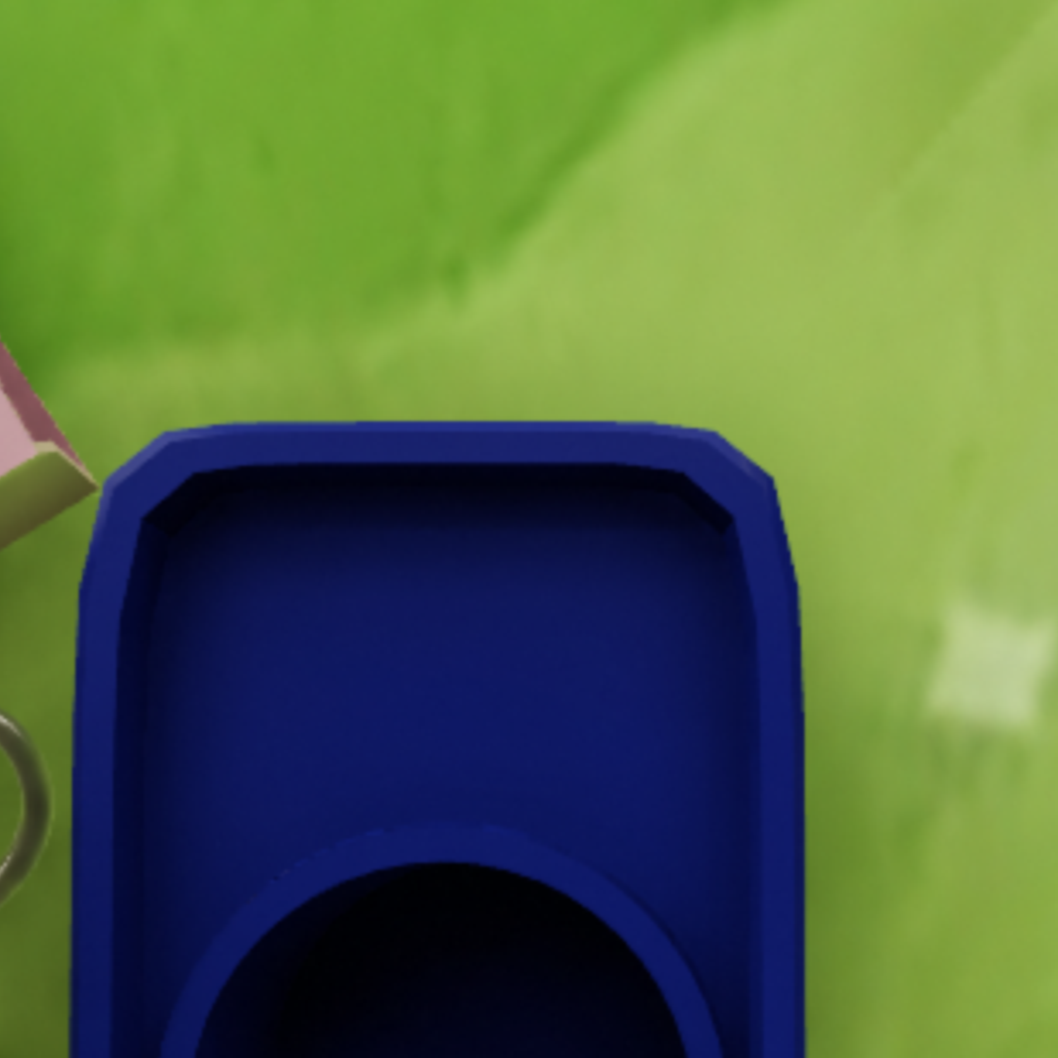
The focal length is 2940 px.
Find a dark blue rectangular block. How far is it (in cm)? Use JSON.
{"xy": [330, 943], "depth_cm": 12.1}
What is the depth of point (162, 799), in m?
0.104
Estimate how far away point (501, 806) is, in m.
0.104
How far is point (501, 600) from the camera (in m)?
0.105
